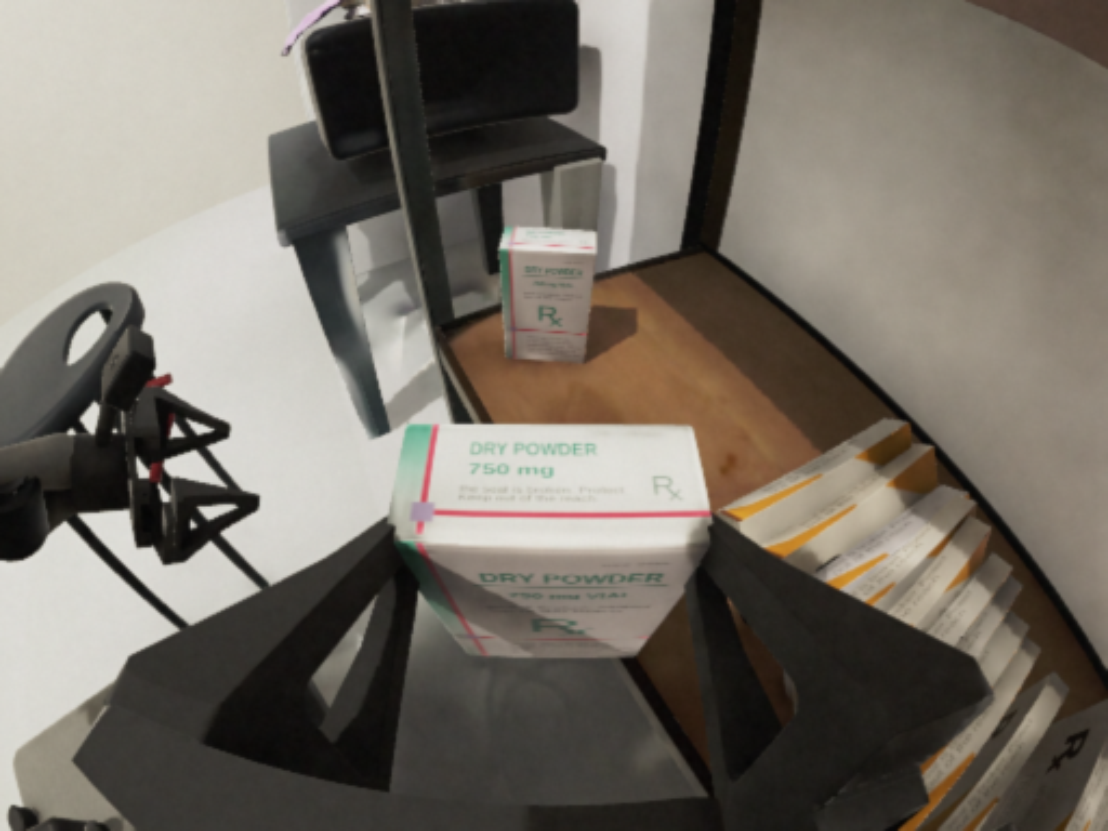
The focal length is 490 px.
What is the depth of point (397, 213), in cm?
107.4
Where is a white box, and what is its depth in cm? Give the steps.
Location: (533, 286)
Edge pixels: (502, 291), (590, 297)
Size in the image = √((590 - 502)² + (297 - 291)²) = 88 px
Physical size ≈ 6.6 cm
Depth = focal length · physical size / size in the image = 490 · 6.6 / 88 = 36.8 cm
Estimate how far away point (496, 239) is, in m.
1.048
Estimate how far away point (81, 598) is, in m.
0.556
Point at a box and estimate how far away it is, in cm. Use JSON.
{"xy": [912, 561], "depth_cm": 19.9}
